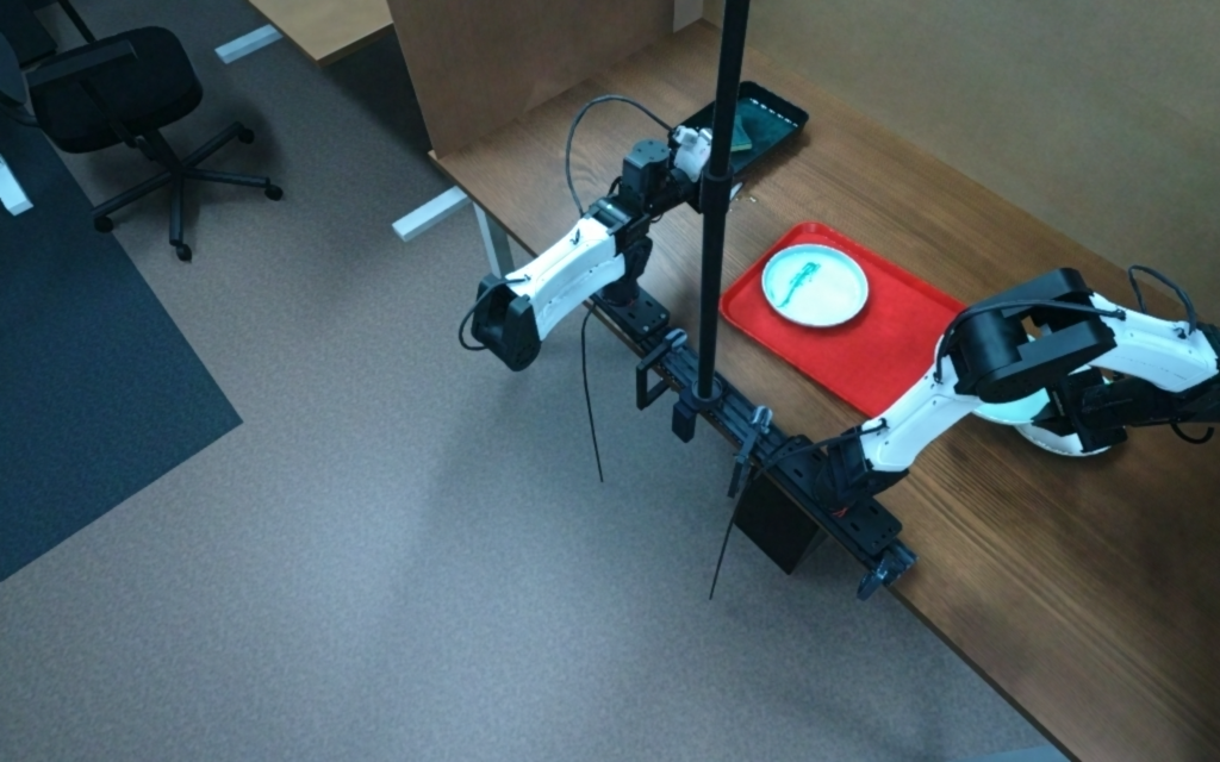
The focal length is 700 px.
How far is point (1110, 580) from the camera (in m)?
1.00
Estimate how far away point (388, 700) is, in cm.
163.8
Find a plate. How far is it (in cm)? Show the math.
Position in the image: (836, 282)
Edge pixels: (762, 286), (867, 286)
Size in the image = 867 - 762 = 105 px
Actual size ≈ 18.5 cm
Depth = focal length × actual size / size in the image = 700 × 18.5 / 105 = 123.3 cm
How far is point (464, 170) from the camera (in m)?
1.49
